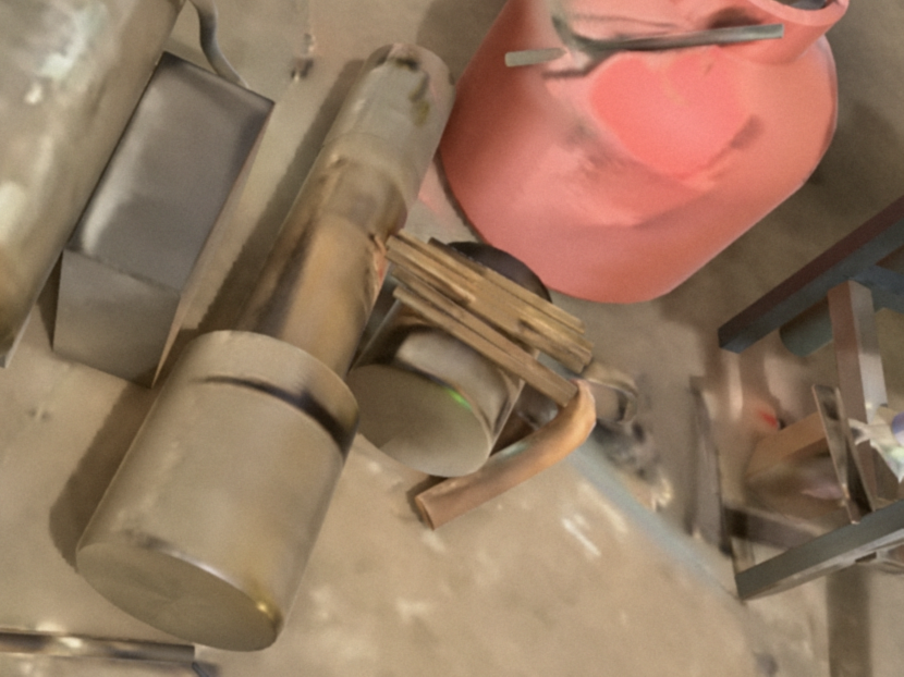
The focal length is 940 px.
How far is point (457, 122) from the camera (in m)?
0.970
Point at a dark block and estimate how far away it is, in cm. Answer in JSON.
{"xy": [126, 290], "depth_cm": 66.5}
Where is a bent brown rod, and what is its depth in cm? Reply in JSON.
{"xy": [601, 399], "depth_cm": 88.0}
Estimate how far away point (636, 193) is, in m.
0.834
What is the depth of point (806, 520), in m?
0.936
